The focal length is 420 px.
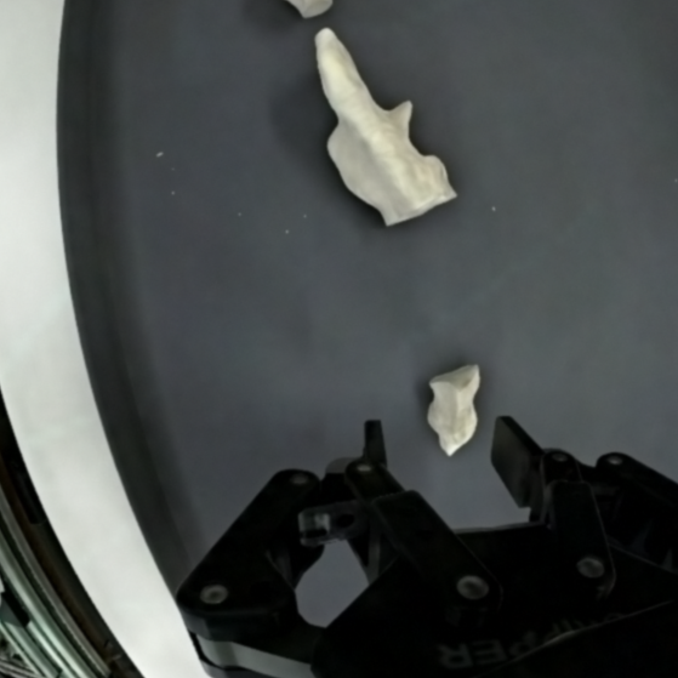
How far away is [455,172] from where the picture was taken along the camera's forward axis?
177mm

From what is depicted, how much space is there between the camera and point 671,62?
0.496 ft

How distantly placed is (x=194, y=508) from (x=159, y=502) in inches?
0.83

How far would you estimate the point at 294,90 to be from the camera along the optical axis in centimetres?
17.1

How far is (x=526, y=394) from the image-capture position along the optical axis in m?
0.197

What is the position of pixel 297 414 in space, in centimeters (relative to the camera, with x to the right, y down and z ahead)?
(-2.1, 3.7, 20.4)

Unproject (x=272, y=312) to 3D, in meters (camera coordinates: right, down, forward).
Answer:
(-0.031, -0.012, 0.194)

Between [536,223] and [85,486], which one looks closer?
[536,223]

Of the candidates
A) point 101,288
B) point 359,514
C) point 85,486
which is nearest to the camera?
point 359,514

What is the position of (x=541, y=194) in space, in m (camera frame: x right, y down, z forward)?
(0.096, -0.070, 0.176)

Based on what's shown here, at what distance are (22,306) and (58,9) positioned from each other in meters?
0.188

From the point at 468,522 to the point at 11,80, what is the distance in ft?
1.280

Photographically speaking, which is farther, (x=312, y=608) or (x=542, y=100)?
(x=312, y=608)

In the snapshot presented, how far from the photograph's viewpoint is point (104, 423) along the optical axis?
18.6 cm

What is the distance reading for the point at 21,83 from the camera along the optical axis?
17.3 centimetres

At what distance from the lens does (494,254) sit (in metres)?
0.184

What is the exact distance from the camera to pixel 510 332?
19.1 cm

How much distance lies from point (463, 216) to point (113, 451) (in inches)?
8.14

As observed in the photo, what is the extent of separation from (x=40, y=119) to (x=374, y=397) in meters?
0.248

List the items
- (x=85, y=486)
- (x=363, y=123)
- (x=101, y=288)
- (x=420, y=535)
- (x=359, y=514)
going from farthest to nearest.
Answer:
(x=85, y=486), (x=101, y=288), (x=363, y=123), (x=359, y=514), (x=420, y=535)

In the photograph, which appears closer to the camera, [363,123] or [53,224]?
[363,123]

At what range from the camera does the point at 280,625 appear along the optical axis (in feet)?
0.214

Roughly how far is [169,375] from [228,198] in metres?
0.093
